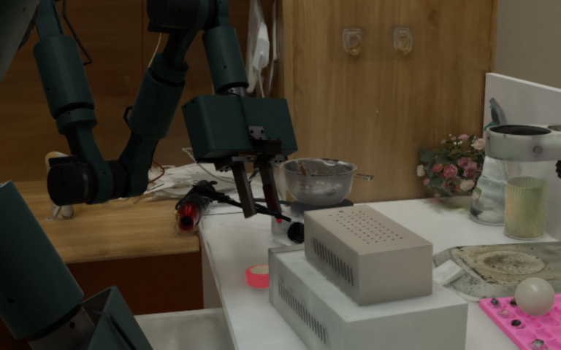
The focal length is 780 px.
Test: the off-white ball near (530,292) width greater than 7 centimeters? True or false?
false
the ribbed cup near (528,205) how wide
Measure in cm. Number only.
6
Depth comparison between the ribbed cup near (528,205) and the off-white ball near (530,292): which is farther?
ribbed cup
